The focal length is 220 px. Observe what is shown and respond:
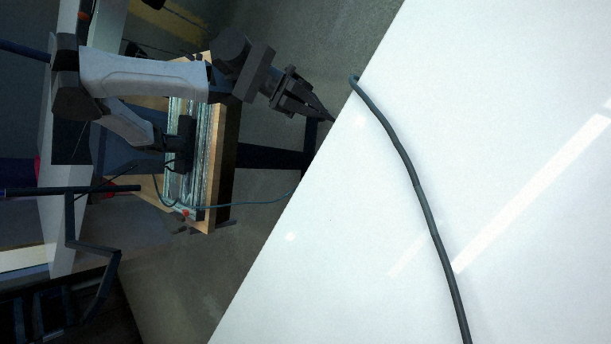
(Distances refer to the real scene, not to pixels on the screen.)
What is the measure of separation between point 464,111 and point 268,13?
1804 millimetres

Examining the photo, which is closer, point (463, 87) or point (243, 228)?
point (463, 87)

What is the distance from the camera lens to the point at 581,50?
0.670 feet

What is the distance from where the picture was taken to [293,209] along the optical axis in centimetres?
38.8

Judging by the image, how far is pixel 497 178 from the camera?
9.31 inches

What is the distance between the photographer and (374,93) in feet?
1.022

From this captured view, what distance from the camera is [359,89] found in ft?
0.978

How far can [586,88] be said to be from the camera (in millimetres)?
202

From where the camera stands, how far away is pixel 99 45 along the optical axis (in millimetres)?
1145

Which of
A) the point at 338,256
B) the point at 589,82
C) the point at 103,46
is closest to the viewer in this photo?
the point at 589,82

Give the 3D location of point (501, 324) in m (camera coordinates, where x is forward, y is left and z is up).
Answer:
(0.233, -0.207, -0.161)

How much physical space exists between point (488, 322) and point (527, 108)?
9.05 inches

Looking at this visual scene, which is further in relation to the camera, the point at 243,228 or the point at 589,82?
the point at 243,228

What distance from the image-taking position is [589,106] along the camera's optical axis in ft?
0.661

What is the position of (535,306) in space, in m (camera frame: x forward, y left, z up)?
(0.219, -0.228, -0.134)

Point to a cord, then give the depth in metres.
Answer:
(433,229), 0.238 metres

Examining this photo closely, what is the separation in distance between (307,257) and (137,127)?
51.4 cm

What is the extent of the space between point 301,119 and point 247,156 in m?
0.657
